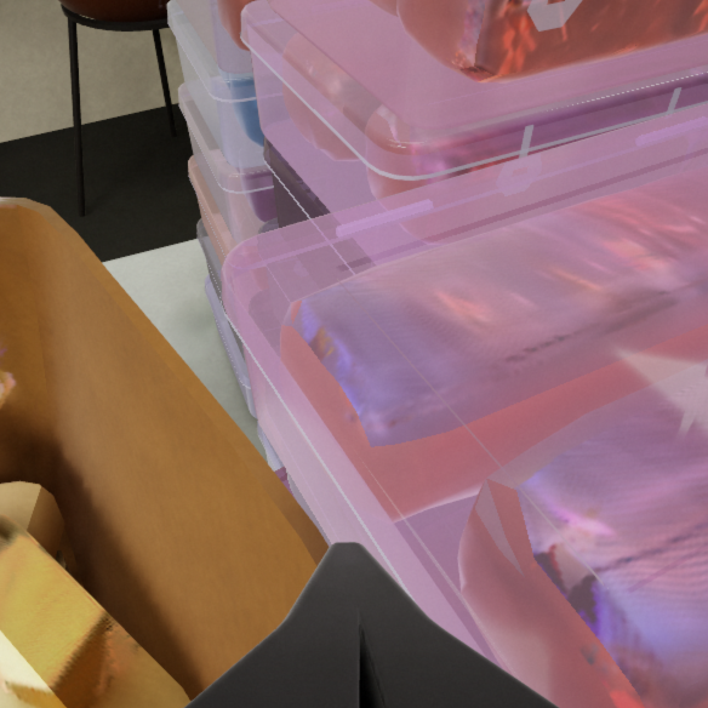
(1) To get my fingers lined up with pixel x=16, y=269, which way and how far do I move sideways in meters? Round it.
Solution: From here, 0.12 m left.
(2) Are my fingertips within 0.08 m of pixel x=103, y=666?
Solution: No
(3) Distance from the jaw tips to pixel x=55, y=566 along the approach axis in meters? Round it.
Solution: Looks like 0.13 m.
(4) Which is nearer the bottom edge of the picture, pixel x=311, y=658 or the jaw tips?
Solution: Pixel x=311, y=658 is nearer the bottom of the picture than the jaw tips.
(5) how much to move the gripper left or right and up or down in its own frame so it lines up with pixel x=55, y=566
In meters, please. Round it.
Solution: It's 0.10 m left and 0.09 m down in the gripper's frame.
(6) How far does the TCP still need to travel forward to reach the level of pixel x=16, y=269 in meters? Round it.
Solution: Looks like 0.18 m.
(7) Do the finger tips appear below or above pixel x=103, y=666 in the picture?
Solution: The finger tips appear above pixel x=103, y=666 in the picture.
